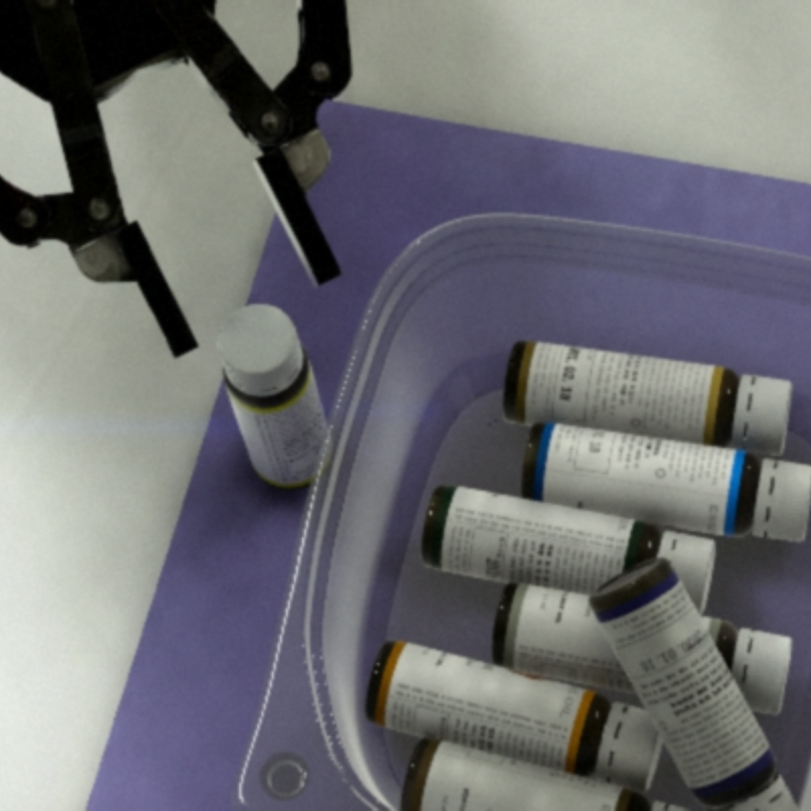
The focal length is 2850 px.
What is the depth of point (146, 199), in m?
0.871
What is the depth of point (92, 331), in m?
0.855
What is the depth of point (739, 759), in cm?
73.4
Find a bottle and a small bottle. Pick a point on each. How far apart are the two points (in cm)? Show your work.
Bottle: at (540, 704), depth ~ 75.6 cm
Small bottle: at (672, 489), depth ~ 77.7 cm
Difference across the image ~ 6.8 cm
Depth difference = 77.7 - 75.6 = 2.1 cm
Distance = sqrt(difference across the image**2 + depth difference**2) = sqrt(6.8**2 + 2.1**2) = 7.1 cm
